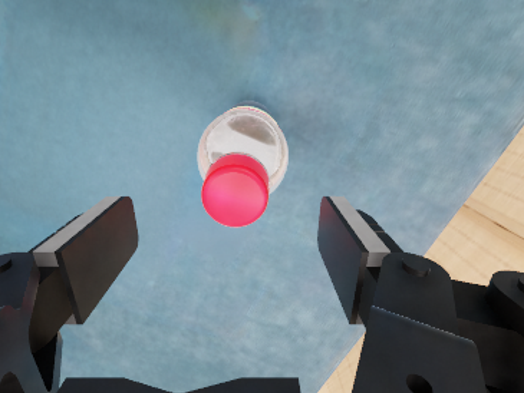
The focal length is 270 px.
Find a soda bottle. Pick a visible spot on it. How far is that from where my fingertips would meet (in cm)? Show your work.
Where the fingertips would meet: at (226, 220), depth ≈ 10.0 cm
Soda bottle: at (244, 126), depth ≈ 15.8 cm
Forward = object depth - fingertip depth = 15.8 - 10.0 = 5.8 cm
Right of the fingertips ≈ 0.5 cm
Down from the fingertips ≈ -4.8 cm
Straight-line distance = √(forward² + right² + down²) = √(5.8² + 0.5² + (-4.8)²) = 7.5 cm
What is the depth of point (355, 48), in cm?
31.1
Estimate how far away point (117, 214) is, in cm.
8.7
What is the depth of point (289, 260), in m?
0.413
